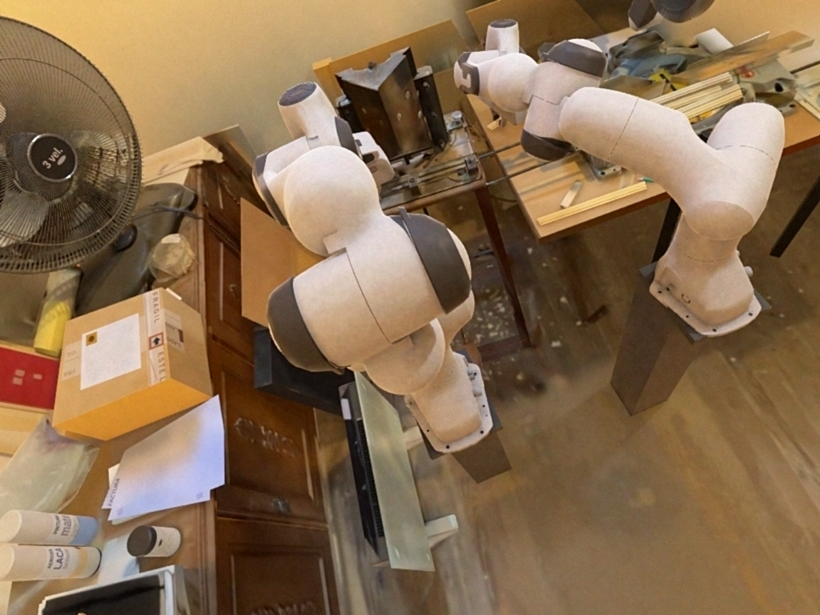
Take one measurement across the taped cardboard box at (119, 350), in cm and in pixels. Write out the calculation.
Real size ≈ 33.0 cm
Edge pixels: (104, 308), (146, 425)
Apparent size = √((146 − 104)² + (425 − 308)²) = 124 px
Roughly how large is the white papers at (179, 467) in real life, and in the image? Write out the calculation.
Real size ≈ 31.9 cm
Edge pixels: (112, 508), (224, 440)
Apparent size = √((224 − 112)² + (508 − 440)²) = 131 px
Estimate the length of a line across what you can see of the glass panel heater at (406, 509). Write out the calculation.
Real size ≈ 58.2 cm
Edge pixels: (388, 402), (417, 569)
Apparent size = √((417 − 388)² + (569 − 402)²) = 169 px
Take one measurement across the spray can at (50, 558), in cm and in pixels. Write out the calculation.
Real size ≈ 6.7 cm
Edge pixels: (50, 546), (50, 578)
Apparent size = 578 − 546 = 32 px
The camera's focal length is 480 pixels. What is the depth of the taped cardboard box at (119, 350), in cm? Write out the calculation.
Distance from the camera = focal length × real size / apparent size = 480 × 33.0 / 124 = 127.7 cm
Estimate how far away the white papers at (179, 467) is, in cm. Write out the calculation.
Distance from the camera = focal length × real size / apparent size = 480 × 31.9 / 131 = 116.9 cm
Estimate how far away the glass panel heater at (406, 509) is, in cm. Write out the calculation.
Distance from the camera = focal length × real size / apparent size = 480 × 58.2 / 169 = 165.3 cm
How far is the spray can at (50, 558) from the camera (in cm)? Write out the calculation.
Distance from the camera = focal length × real size / apparent size = 480 × 6.7 / 32 = 100.5 cm
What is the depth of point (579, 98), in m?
0.816
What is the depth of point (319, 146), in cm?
76.4
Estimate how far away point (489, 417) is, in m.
1.044
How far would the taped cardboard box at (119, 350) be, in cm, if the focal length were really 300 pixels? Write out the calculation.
Distance from the camera = focal length × real size / apparent size = 300 × 33.0 / 124 = 79.8 cm
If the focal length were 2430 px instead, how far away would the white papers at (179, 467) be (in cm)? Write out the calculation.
Distance from the camera = focal length × real size / apparent size = 2430 × 31.9 / 131 = 591.7 cm
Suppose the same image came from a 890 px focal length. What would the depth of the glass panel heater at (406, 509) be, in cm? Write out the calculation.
Distance from the camera = focal length × real size / apparent size = 890 × 58.2 / 169 = 306.5 cm
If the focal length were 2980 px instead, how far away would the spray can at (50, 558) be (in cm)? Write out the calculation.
Distance from the camera = focal length × real size / apparent size = 2980 × 6.7 / 32 = 623.9 cm
